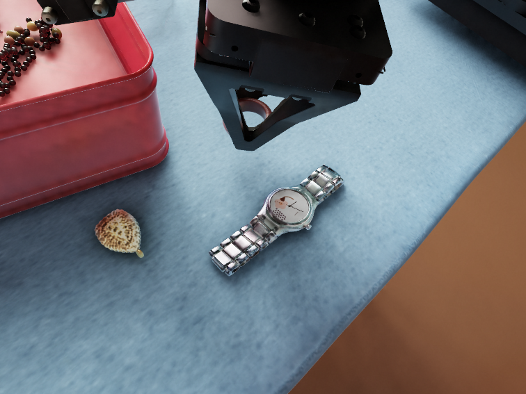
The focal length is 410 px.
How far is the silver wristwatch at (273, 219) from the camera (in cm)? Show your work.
Actual span ≈ 9.3 cm
Edges: (210, 257), (343, 179)
Span in the image = √((343 - 210)² + (257 - 179)²) = 154 px
Distance from the camera = focal length · actual span / span in the image = 410 · 9.3 / 154 = 24.8 cm
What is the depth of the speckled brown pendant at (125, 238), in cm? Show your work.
Actual span ≈ 3.0 cm
Edges: (104, 217), (143, 256)
Span in the image = √((143 - 104)² + (256 - 217)²) = 55 px
Distance from the camera = focal length · actual span / span in the image = 410 · 3.0 / 55 = 22.4 cm
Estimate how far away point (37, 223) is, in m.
0.216
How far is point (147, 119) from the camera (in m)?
0.216
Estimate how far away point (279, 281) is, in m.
0.223
